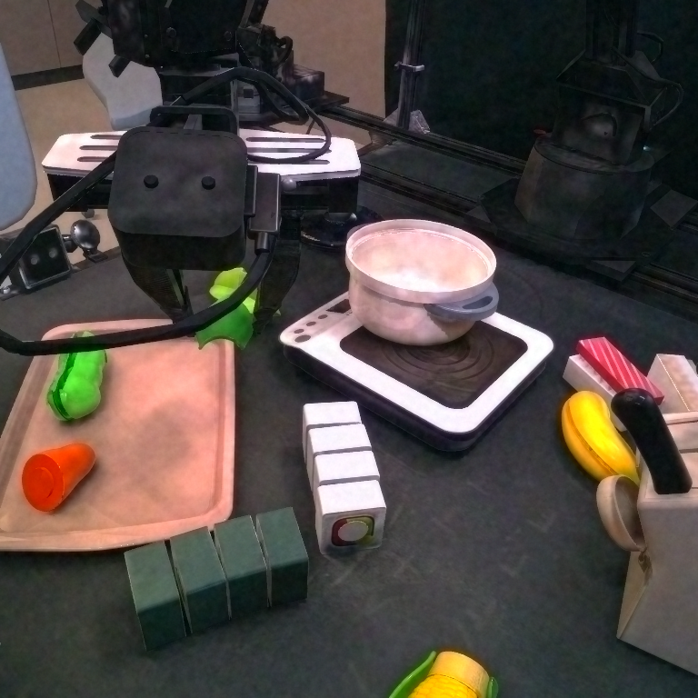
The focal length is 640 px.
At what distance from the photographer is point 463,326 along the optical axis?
48.8 cm

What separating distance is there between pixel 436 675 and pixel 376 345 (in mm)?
251

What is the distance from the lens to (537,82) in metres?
0.846

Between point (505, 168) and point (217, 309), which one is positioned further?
point (505, 168)

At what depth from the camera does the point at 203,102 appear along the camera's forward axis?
0.273m

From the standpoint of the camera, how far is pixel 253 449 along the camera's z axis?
1.457 ft

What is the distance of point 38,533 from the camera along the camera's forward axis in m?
0.364

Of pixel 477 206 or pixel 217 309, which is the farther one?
pixel 477 206

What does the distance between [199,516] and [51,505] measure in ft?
0.296

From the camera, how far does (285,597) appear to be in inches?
13.63

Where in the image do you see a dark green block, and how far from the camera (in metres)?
(189, 548), 0.332 metres

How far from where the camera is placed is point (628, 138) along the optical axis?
2.100ft

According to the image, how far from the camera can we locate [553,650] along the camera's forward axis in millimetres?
341

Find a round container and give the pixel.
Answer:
[405,279]

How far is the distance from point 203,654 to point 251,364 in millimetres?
239

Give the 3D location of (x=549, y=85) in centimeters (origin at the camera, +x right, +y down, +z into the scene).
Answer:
(26.3, -34.6, 84.3)

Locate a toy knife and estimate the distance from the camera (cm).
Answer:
(650, 436), 27.5 cm

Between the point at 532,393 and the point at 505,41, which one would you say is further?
the point at 505,41

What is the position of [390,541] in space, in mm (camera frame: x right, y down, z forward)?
(25, 117, 390)

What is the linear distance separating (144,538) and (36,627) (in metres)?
0.067
